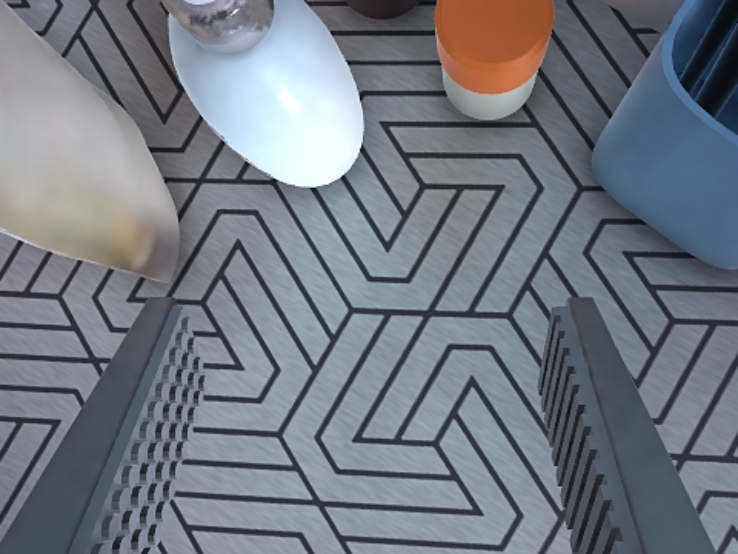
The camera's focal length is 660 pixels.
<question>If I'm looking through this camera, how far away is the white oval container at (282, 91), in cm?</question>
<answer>Roughly 19.6 centimetres.</answer>
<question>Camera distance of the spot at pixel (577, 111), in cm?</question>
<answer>Roughly 25.3 centimetres.</answer>
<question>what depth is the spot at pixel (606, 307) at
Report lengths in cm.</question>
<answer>Roughly 24.5 centimetres.</answer>
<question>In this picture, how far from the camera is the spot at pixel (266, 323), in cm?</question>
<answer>Roughly 26.4 centimetres.</answer>
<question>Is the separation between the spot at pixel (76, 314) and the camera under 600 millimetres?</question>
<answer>Yes.</answer>
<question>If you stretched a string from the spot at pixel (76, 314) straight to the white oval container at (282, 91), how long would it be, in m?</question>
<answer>Roughly 0.143 metres.</answer>
